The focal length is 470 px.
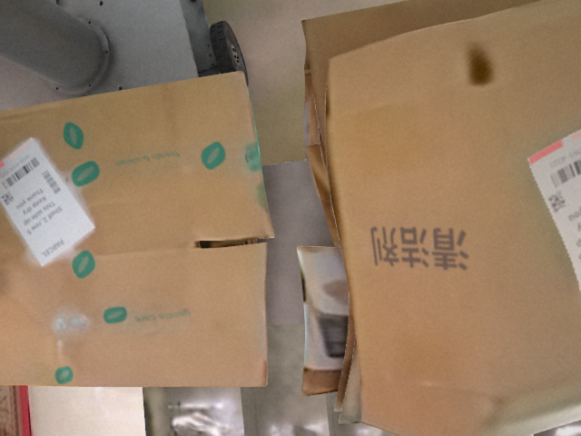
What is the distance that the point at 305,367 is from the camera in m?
0.509

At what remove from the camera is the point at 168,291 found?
0.523 meters

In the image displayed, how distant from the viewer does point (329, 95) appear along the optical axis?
1.418 ft

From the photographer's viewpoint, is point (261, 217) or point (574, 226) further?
point (261, 217)

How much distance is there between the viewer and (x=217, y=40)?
4.150 feet

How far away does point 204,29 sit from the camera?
1.324 metres

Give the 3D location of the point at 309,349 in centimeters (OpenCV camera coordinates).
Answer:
(2.0, 14.1, 50.8)

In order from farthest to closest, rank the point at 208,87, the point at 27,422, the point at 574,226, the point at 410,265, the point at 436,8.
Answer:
the point at 27,422 > the point at 208,87 > the point at 436,8 > the point at 410,265 > the point at 574,226

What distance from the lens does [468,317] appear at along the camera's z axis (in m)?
0.387

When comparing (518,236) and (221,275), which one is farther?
(221,275)

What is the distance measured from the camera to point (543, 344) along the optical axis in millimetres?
366

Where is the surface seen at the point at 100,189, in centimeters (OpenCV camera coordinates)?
(-21.9, -3.3, 54.4)

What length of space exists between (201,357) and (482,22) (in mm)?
415

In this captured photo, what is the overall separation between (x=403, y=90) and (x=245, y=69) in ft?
3.678

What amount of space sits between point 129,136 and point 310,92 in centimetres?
21.3

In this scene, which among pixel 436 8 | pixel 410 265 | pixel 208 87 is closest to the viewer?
pixel 410 265

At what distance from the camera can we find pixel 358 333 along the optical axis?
0.444 meters

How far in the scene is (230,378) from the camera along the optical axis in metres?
0.505

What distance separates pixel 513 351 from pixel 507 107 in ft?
0.624

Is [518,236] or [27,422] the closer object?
[518,236]

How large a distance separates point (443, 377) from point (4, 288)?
0.500 meters

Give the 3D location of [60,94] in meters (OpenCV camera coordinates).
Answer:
(-0.567, -0.303, 1.165)

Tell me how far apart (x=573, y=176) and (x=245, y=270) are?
0.314 metres
